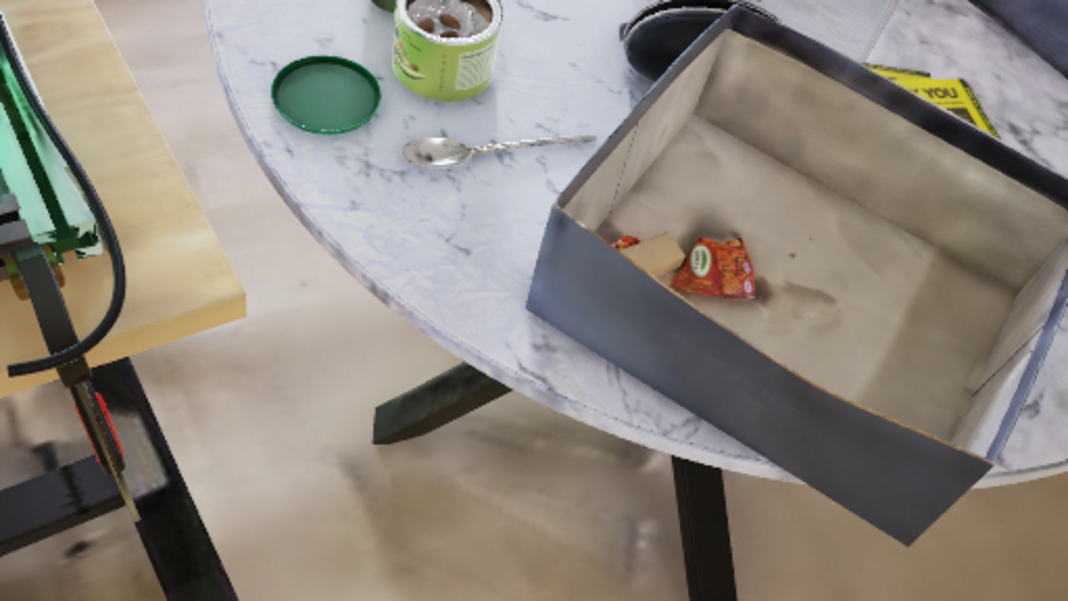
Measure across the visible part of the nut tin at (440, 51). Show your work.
Real span ~ 8.5 cm
Edges: (392, 51), (495, 51)
Span in pixels = 495 - 392 = 103 px
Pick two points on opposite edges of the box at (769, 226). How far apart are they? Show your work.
Real span ~ 32.3 cm
Edges: (615, 131), (1030, 388)
Span in pixels = sqrt((1030 - 615)**2 + (388 - 131)**2) = 488 px
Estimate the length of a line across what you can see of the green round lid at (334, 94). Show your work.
Real span ~ 8.8 cm
Edges: (271, 94), (381, 94)
Span in pixels = 381 - 271 = 110 px
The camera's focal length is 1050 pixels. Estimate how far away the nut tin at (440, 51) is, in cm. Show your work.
Distance from the camera = focal length * real span / span in pixels = 1050 * 8.5 / 103 = 86.7 cm
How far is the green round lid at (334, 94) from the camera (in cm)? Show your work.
Distance from the camera = focal length * real span / span in pixels = 1050 * 8.8 / 110 = 84.0 cm
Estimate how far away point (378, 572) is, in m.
1.37
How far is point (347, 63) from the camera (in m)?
0.87
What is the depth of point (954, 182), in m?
0.81
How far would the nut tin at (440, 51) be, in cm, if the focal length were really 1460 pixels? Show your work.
Distance from the camera = focal length * real span / span in pixels = 1460 * 8.5 / 103 = 120.5 cm
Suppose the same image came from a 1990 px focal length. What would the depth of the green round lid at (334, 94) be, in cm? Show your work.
Distance from the camera = focal length * real span / span in pixels = 1990 * 8.8 / 110 = 159.2 cm
